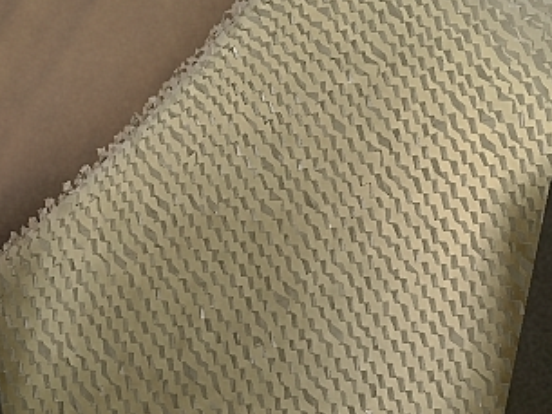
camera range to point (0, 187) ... 4 inches
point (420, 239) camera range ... 3 inches
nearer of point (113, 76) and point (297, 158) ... point (297, 158)
